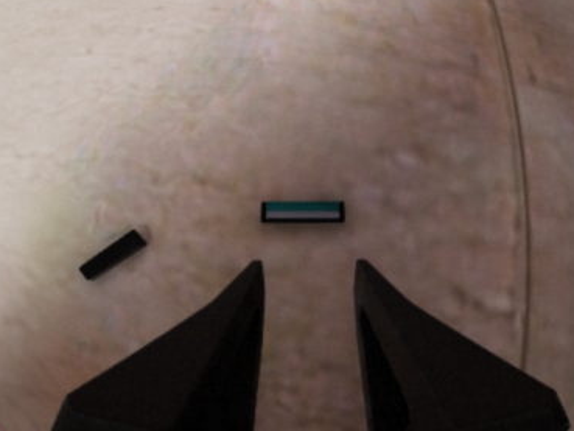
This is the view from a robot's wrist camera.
Q: How far from the camera would you say point (400, 288) is?
A: 6.4in
Q: How far from the camera would you say the razor cartridge @ (304, 210) is?
A: 6.8in
Q: How far from the camera would you say the small black bar @ (97, 266) is?
A: 6.7in
Q: How far from the camera would you say point (549, 201) is?
A: 6.7in
